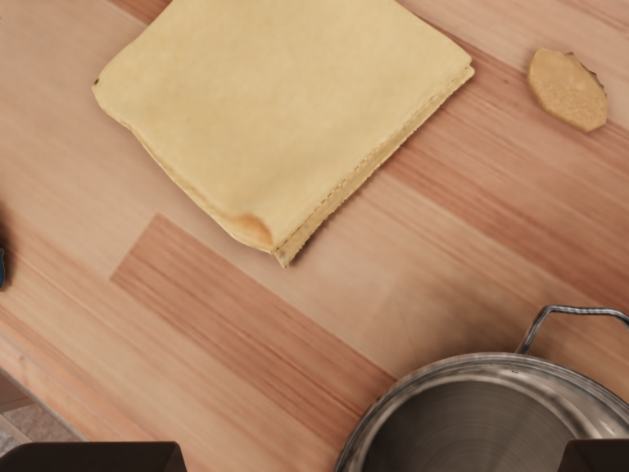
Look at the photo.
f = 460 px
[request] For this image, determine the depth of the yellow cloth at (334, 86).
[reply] 6.6 in
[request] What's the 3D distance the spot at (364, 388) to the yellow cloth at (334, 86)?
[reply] 4.3 in
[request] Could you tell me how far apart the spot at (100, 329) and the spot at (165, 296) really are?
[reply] 1.1 in
